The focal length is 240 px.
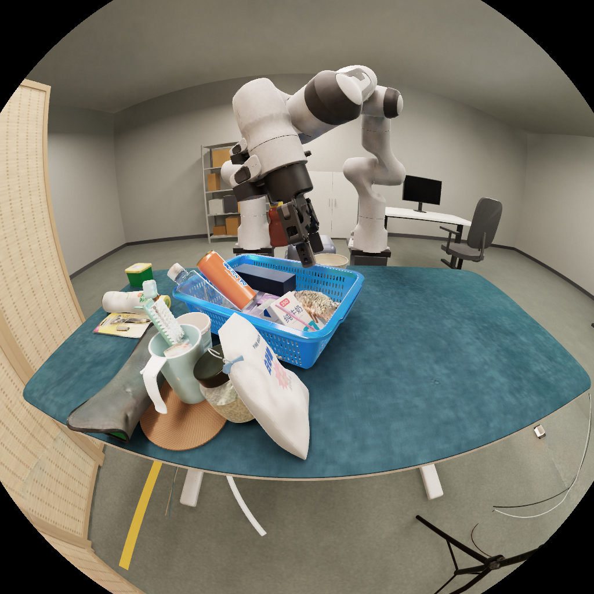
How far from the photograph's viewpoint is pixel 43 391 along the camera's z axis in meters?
0.28

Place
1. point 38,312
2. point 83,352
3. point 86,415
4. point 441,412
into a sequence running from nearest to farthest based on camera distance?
1. point 86,415
2. point 441,412
3. point 83,352
4. point 38,312

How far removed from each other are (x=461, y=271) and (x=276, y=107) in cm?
90.5

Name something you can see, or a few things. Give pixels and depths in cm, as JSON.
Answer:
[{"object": "light stand", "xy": [422, 520], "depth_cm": 54.7}, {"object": "orange can", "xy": [210, 260], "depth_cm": 48.7}, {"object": "white bag", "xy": [242, 353], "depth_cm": 23.5}, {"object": "blue basket", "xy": [353, 287], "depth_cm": 45.2}, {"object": "light green brush", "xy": [155, 311], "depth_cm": 28.1}]

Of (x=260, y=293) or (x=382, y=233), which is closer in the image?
(x=260, y=293)

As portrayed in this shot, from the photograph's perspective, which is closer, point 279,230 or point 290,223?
point 290,223

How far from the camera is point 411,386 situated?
1.175ft

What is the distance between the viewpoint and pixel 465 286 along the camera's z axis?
699 mm

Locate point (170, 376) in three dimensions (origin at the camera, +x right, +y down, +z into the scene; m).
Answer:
(-0.172, 0.109, 0.286)

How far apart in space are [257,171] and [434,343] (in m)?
0.48

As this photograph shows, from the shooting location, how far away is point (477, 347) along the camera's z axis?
42.5 cm

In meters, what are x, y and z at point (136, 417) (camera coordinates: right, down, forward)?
(-0.219, 0.164, 0.248)

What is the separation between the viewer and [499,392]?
30.8 centimetres

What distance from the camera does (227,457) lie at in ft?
0.84

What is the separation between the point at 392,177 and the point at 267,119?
2.215 ft

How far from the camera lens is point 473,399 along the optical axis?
30.9 cm

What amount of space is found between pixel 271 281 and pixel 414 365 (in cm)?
34.2

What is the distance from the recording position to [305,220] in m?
0.36
